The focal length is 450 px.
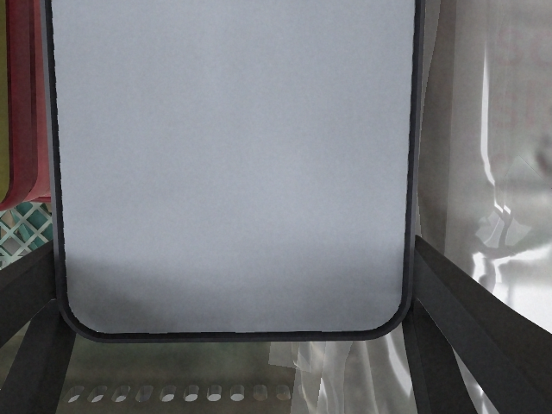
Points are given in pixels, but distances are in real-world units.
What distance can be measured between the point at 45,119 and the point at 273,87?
0.09 metres

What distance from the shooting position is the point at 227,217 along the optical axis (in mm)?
94

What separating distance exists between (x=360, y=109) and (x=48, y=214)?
0.29 meters

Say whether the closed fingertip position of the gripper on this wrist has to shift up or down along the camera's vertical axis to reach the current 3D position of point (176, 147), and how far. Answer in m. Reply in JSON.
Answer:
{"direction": "up", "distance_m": 0.023}

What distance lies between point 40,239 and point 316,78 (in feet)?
0.97

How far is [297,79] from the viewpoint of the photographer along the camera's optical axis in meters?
0.09

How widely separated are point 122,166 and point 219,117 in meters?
0.02

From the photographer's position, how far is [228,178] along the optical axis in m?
0.09

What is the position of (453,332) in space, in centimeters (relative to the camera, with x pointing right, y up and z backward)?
(3.0, -2.1, -7.8)

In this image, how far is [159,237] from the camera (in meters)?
0.09

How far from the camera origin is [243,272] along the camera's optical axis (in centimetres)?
9.6

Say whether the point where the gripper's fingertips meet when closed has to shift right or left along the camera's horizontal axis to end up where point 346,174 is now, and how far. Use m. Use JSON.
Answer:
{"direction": "right", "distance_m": 0.023}

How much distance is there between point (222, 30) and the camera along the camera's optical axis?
8.9 cm

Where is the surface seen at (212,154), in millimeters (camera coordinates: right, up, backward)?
(-13, 11, -92)

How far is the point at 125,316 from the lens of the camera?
96mm

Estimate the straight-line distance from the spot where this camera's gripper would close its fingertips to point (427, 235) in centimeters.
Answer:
5.9

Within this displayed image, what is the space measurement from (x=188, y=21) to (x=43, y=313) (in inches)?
2.69

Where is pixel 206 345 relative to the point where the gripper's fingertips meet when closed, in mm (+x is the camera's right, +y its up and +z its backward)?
(-40, -86, -209)

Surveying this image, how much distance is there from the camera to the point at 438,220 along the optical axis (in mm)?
129

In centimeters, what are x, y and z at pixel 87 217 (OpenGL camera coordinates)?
(-3.9, -0.2, -9.3)

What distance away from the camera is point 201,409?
0.806 ft

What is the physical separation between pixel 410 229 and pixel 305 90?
3.6cm
